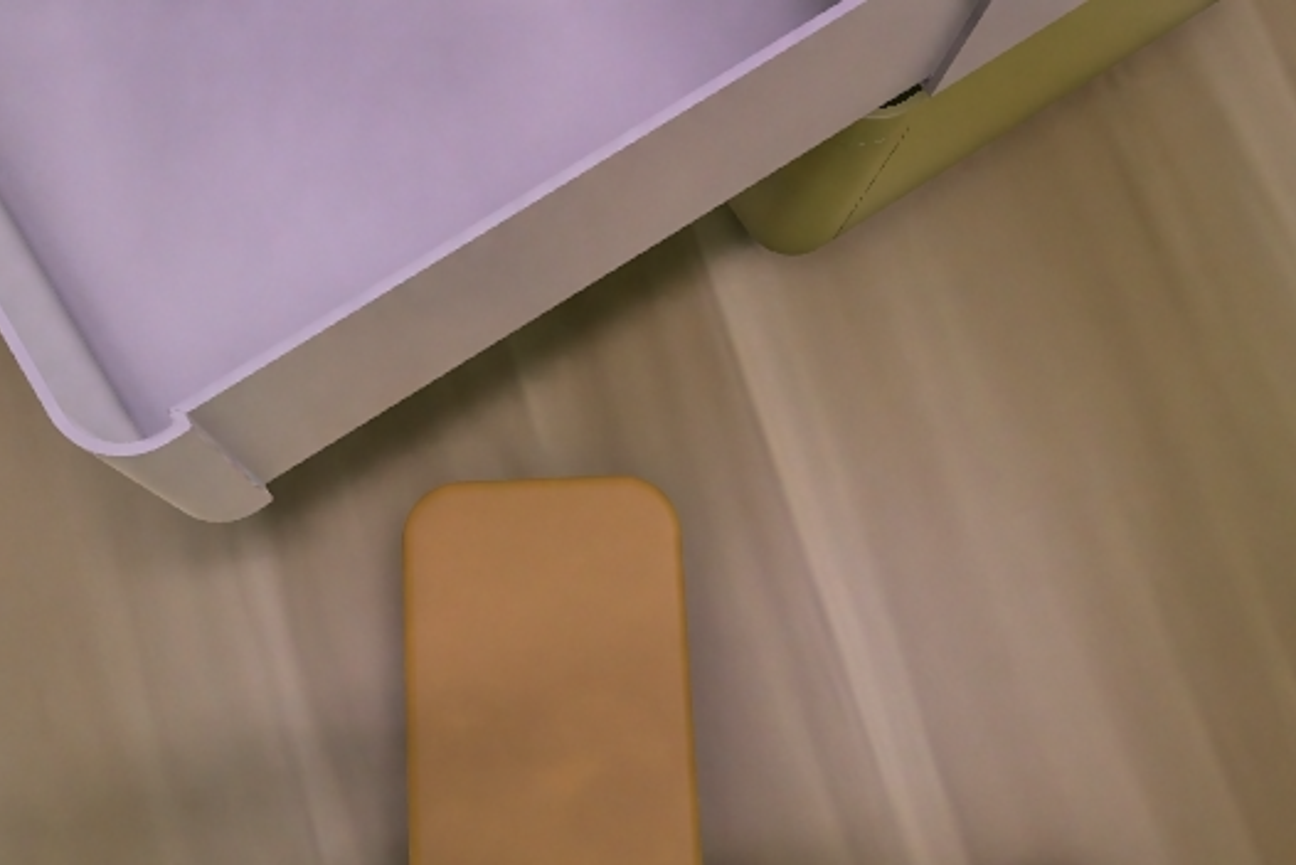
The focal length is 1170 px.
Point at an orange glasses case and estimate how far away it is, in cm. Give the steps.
Position in the image: (577, 688)
Edges: (406, 775), (696, 768)
Size in pixels = √((696 - 406)² + (775 - 768)²) = 290 px
True size ≈ 6.6 cm
Distance = focal length × true size / size in pixels = 1170 × 6.6 / 290 = 26.6 cm
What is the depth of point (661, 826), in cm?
26.4
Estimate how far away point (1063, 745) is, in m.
0.30
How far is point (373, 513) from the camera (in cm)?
31.2
